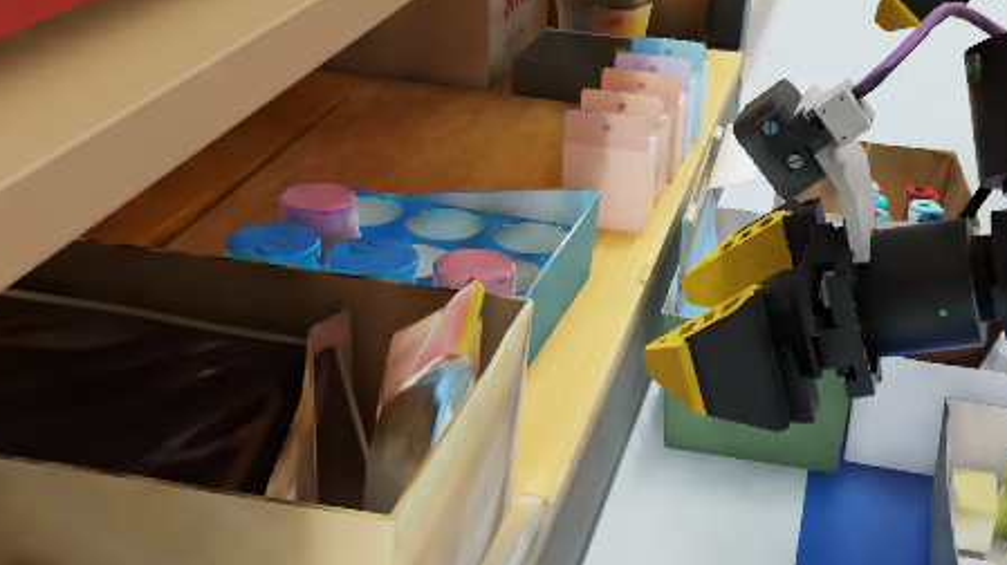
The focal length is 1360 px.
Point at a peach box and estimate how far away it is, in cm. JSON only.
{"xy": [602, 140], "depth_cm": 86.5}
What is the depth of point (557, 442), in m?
0.66
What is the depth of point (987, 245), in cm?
57.7
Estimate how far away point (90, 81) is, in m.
0.27
